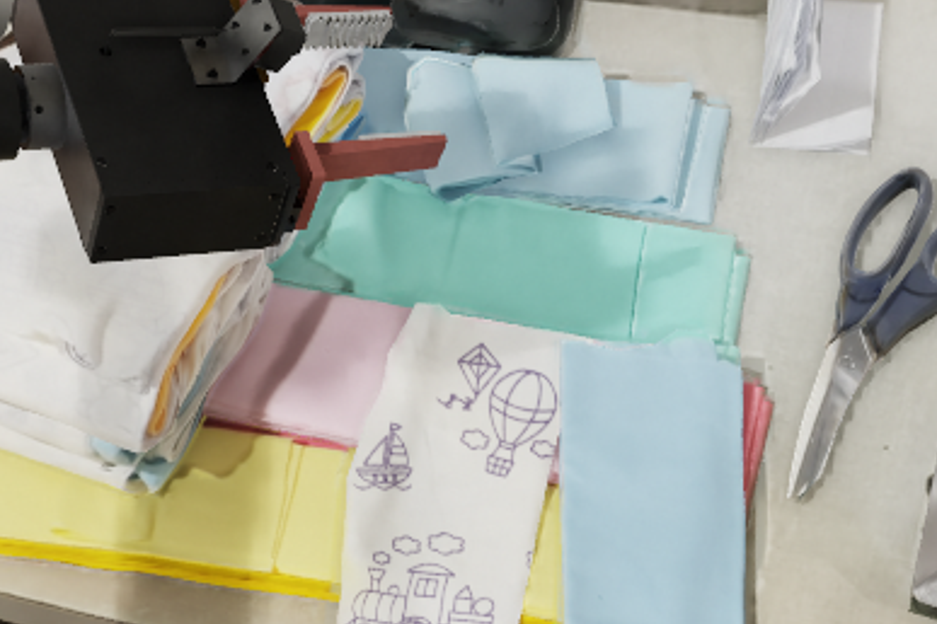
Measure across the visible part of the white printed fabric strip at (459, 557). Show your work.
Actual size ≈ 9.9 cm
Opposite edges: (344, 530), (529, 574)
Size in the image = √((529 − 344)² + (574 − 530)²) = 190 px
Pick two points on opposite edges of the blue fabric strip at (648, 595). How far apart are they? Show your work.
Actual size ≈ 9.4 cm
Opposite edges: (564, 594), (743, 597)
Size in the image = √((743 − 564)² + (597 − 594)²) = 179 px
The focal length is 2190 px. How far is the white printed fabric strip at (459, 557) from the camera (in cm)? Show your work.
Depth = focal length × actual size ÷ size in the image = 2190 × 9.9 ÷ 190 = 114.1 cm
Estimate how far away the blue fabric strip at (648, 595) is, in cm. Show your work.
Depth = focal length × actual size ÷ size in the image = 2190 × 9.4 ÷ 179 = 115.0 cm
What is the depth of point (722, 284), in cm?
122.6
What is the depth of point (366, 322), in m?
1.20
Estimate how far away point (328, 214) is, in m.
1.25
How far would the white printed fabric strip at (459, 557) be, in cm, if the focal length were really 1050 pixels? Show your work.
Depth = focal length × actual size ÷ size in the image = 1050 × 9.9 ÷ 190 = 54.7 cm
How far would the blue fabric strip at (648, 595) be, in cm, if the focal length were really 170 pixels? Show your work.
Depth = focal length × actual size ÷ size in the image = 170 × 9.4 ÷ 179 = 8.9 cm
